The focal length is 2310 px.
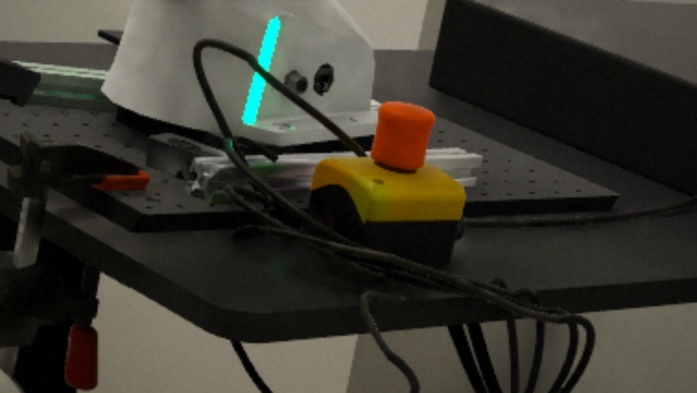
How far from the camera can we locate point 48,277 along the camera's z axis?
148.8 cm

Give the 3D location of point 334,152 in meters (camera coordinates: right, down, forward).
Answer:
(-0.010, -0.032, 1.661)

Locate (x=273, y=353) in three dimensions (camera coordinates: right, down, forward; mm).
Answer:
(-100, 210, 3100)

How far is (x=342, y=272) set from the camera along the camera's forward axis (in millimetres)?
1472

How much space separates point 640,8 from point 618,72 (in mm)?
292

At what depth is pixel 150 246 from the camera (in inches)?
56.85

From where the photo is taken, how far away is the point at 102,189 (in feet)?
4.883

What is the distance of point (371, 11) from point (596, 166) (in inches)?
42.87

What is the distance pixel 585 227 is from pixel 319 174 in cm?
27.3

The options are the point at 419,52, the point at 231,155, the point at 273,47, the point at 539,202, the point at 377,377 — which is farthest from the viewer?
the point at 377,377

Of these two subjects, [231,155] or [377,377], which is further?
[377,377]

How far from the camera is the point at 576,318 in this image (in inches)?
56.82

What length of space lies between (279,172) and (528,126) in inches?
19.24

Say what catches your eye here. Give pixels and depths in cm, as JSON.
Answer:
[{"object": "emergency stop button", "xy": [393, 131], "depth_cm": 150.1}]

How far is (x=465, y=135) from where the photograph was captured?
1.868 meters

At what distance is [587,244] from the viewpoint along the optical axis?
166.1 centimetres

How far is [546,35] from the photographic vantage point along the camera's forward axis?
1978 millimetres

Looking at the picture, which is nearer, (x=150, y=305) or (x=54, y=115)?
(x=54, y=115)
